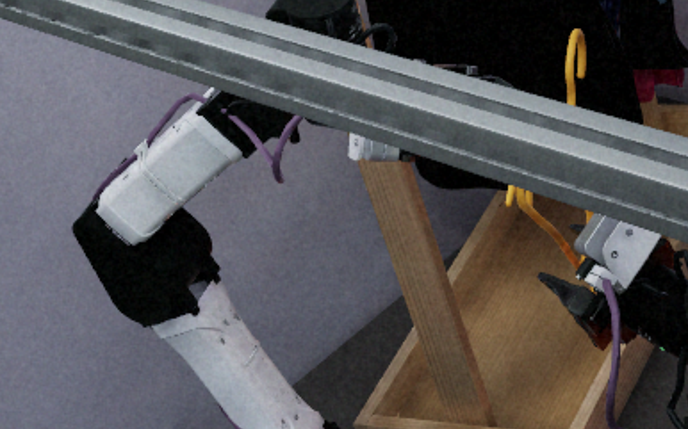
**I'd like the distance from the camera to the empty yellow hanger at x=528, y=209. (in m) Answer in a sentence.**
From where the picture was taken, the empty yellow hanger at x=528, y=209 is about 1.64 metres away.

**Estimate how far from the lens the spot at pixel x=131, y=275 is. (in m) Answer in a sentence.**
The z-distance from the camera to the spot at pixel x=131, y=275 is 1.90 metres.

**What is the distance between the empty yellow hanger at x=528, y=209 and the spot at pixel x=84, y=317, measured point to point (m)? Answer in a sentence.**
The actual distance between the empty yellow hanger at x=528, y=209 and the spot at pixel x=84, y=317 is close to 0.74 metres.

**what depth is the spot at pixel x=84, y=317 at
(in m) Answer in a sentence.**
The z-distance from the camera to the spot at pixel x=84, y=317 is 2.24 metres.

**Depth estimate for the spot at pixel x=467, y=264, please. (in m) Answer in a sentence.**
In this image, the depth of the spot at pixel x=467, y=264 is roughly 2.38 metres.

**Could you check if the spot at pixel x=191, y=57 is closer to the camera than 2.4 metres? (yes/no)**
yes

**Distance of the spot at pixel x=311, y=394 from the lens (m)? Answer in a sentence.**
Judging by eye, the spot at pixel x=311, y=394 is 2.35 metres from the camera.

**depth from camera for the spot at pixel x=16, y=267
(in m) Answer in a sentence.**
In camera coordinates, the spot at pixel x=16, y=267 has a depth of 2.17 metres.

